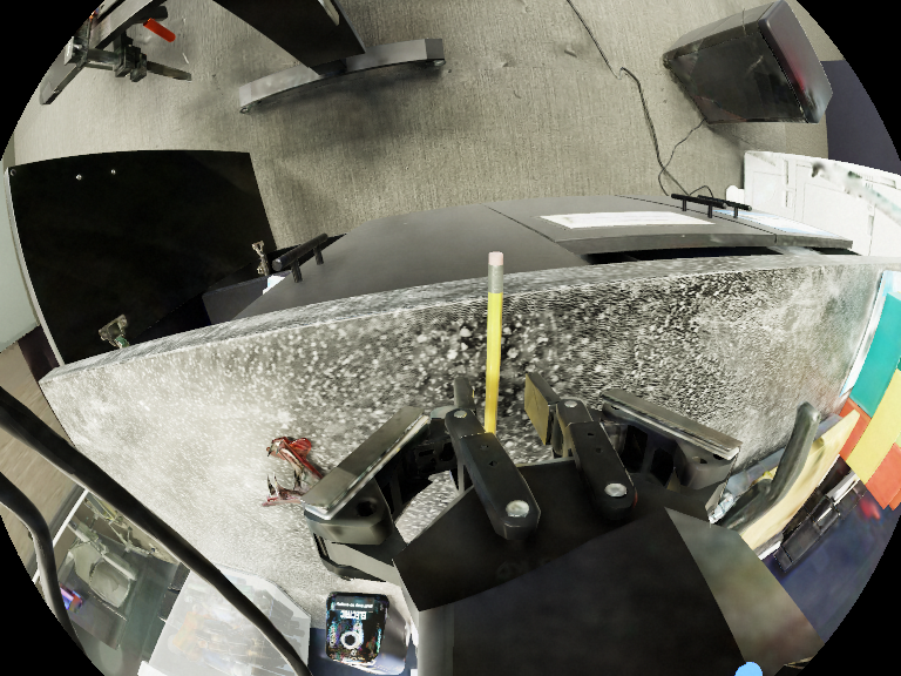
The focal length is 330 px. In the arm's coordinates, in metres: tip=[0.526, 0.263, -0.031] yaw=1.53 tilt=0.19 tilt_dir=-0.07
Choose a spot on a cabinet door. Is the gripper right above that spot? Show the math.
Cabinet door: pixel (677, 227)
Going straight down, the gripper lands at: (492, 378)
Error right in the image ≈ 0.304 m
Error up in the image ≈ 0.064 m
Image right, in the arm's axes = (cos(yaw), sin(yaw)) = (cos(1.53), sin(1.53)) = (0.041, 0.999)
Image up, in the arm's axes = (-sin(yaw), cos(yaw)) = (-0.999, 0.041)
Move = error right * image right + error up * image up = 0.304 * (0.041, 0.999) + 0.064 * (-0.999, 0.041) = (-0.051, 0.306) m
New position = tip + move = (0.526, 0.263) + (-0.051, 0.306) = (0.475, 0.569) m
Length of the move = sqrt((-0.051)^2 + 0.306^2) = 0.310 m
Lined up (within 0.02 m)? 0.310 >= 0.02, so no
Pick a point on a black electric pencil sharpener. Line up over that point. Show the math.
Black electric pencil sharpener: pixel (373, 622)
Going straight down, the gripper lands at: (492, 378)
Error right in the image ≈ -0.129 m
Error up in the image ≈ -0.337 m
Image right, in the arm's axes = (cos(yaw), sin(yaw)) = (cos(1.53), sin(1.53)) = (0.041, 0.999)
Image up, in the arm's axes = (-sin(yaw), cos(yaw)) = (-0.999, 0.041)
Move = error right * image right + error up * image up = -0.129 * (0.041, 0.999) + (-0.337) * (-0.999, 0.041) = (0.331, -0.143) m
New position = tip + move = (0.526, 0.263) + (0.331, -0.143) = (0.857, 0.120) m
Length of the move = sqrt(0.331^2 + (-0.143)^2) = 0.361 m
Lined up already (within 0.02 m)? 0.361 >= 0.02, so no
